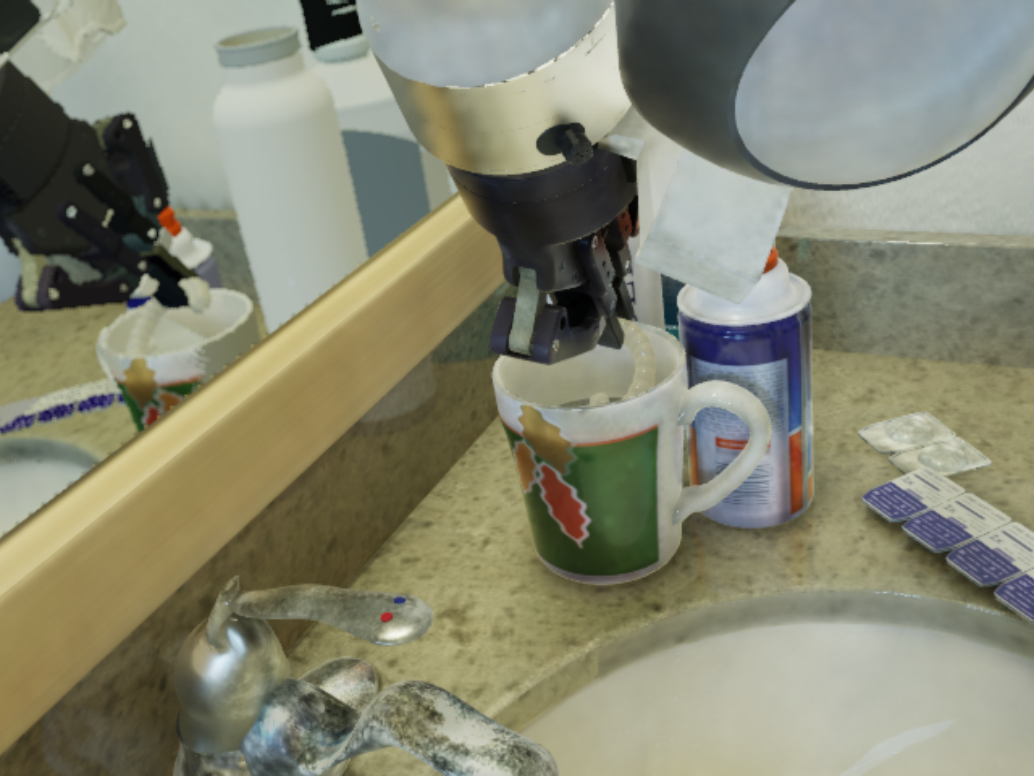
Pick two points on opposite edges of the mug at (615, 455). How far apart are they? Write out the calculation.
Physical size ≈ 12.2 cm
Edges: (518, 480), (768, 416)
Apparent size = √((768 - 518)² + (480 - 416)²) = 258 px
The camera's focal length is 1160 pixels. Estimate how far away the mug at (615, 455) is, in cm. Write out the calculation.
Distance from the camera = focal length × physical size / apparent size = 1160 × 12.2 / 258 = 54.9 cm
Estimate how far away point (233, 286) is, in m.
0.532
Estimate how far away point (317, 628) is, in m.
0.583
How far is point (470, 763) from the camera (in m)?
0.395
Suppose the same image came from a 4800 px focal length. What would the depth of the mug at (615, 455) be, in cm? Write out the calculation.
Distance from the camera = focal length × physical size / apparent size = 4800 × 12.2 / 258 = 227.0 cm
